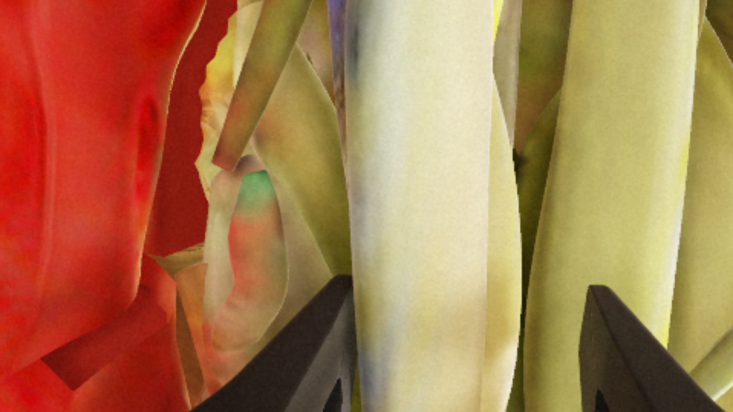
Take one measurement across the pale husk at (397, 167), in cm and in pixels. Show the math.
Physical size ~ 1.9 cm
Edge pixels: (347, 167), (489, 167)
Size in pixels = 489 - 347 = 142 px
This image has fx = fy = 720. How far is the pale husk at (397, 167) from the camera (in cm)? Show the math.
Depth = focal length * physical size / size in pixels = 720 * 1.9 / 142 = 9.6 cm
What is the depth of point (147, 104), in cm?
11.9
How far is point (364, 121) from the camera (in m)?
0.093
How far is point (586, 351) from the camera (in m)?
0.106
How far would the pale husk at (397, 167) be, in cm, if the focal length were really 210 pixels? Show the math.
Depth = focal length * physical size / size in pixels = 210 * 1.9 / 142 = 2.8 cm
